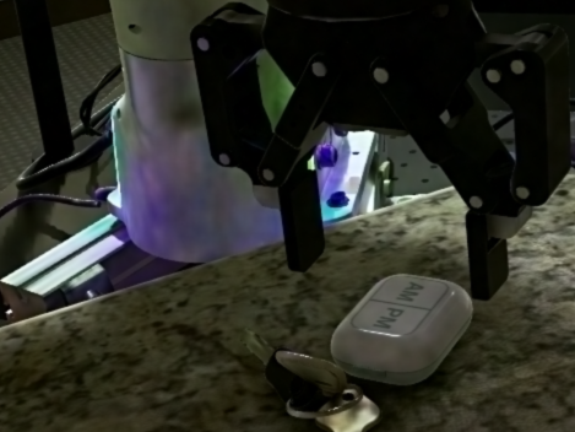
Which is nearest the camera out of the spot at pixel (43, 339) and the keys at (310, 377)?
Out of the spot at pixel (43, 339) and the keys at (310, 377), closest to the camera is the keys at (310, 377).
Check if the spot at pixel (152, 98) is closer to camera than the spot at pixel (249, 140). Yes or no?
no
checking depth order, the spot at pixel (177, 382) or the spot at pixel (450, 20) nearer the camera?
Between the spot at pixel (450, 20) and the spot at pixel (177, 382), the nearer to the camera turns out to be the spot at pixel (450, 20).
